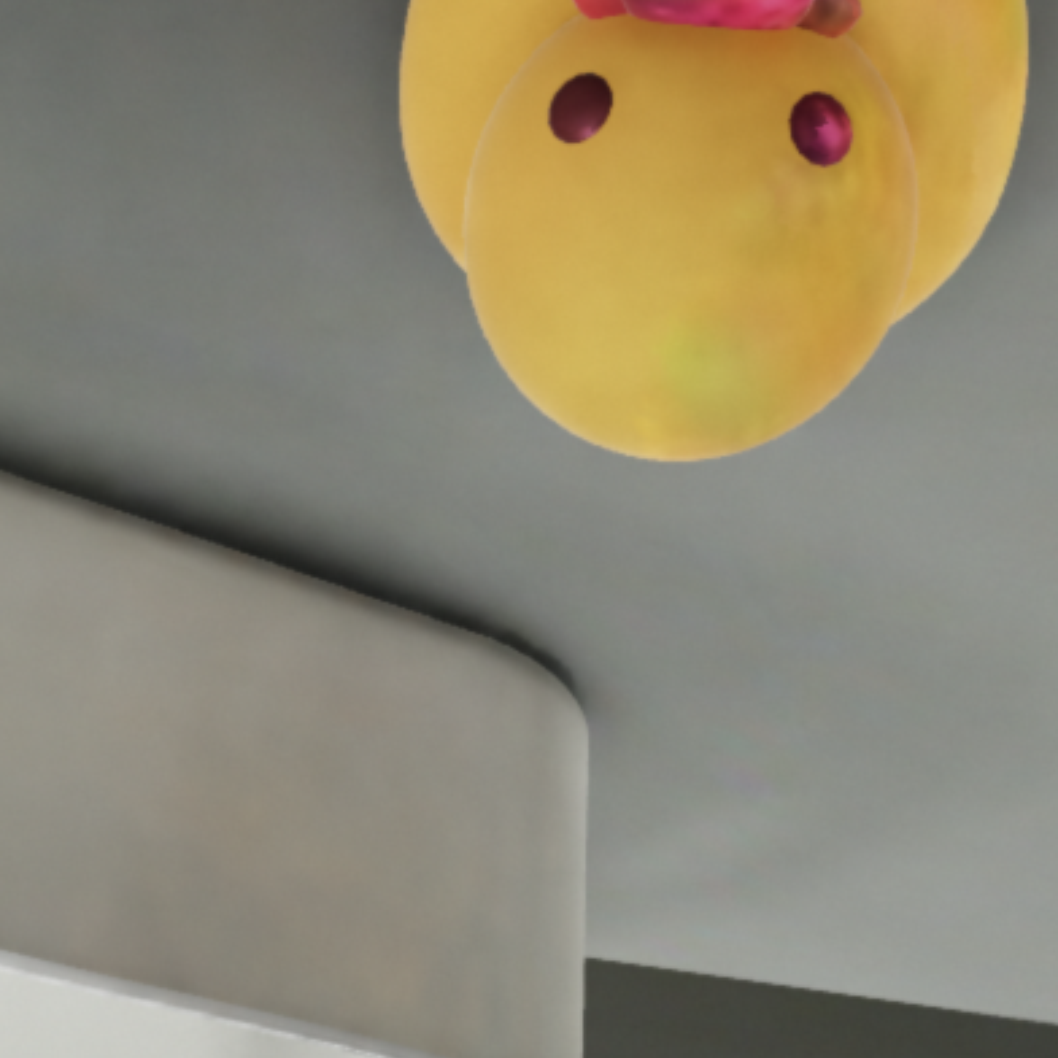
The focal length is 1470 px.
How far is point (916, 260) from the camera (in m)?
0.149
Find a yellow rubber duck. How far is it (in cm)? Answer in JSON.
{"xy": [711, 144], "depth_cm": 10.9}
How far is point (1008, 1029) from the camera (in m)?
1.133
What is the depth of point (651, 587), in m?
0.269
